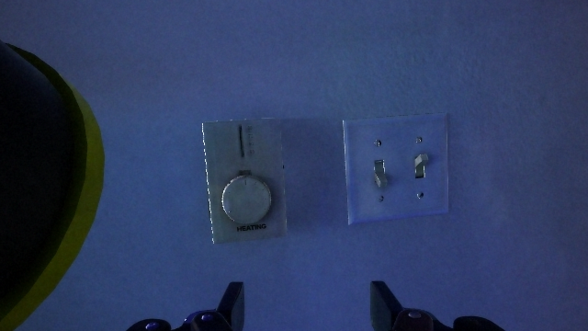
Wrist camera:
estimated depth of the spot at <320, 154> = 14.0 inches
camera-to-thermostat dial @ <250, 204> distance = 11.9 inches
lens-to-spot at <452, 216> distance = 15.0 inches
depth gap the spot at <519, 153> vs the spot at <31, 212> = 14.4 inches
